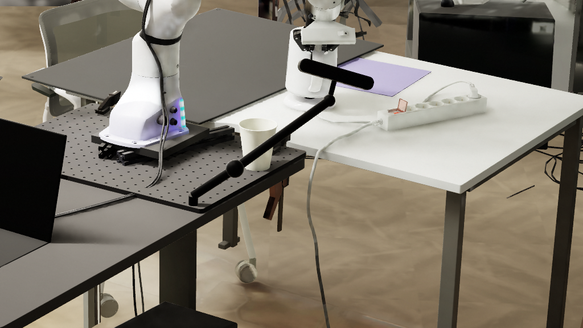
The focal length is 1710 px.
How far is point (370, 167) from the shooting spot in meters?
4.126

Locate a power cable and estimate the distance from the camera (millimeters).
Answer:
[327, 320], 4311 millimeters

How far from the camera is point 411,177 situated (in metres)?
4.071

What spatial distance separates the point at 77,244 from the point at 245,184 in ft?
1.580

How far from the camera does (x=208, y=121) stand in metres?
4.362

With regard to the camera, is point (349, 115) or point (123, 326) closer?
point (123, 326)

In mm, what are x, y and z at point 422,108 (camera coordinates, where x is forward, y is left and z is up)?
(4422, -339, 143)

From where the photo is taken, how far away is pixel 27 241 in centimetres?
354.9

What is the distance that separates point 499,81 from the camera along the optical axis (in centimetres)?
474.5

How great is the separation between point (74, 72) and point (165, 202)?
102.9 centimetres

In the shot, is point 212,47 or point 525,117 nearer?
point 525,117

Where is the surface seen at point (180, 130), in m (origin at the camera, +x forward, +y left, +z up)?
(4.052, 0.263, 0.080)

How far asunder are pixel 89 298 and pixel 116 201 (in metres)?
1.088

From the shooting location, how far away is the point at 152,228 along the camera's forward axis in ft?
11.928

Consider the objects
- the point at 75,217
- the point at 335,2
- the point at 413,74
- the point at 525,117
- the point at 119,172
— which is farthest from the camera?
the point at 413,74

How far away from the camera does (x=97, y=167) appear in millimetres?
3945

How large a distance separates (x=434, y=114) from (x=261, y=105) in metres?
0.458

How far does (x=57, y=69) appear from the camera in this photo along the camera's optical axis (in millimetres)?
4696

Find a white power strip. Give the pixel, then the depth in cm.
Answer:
(417, 115), 436.9 cm
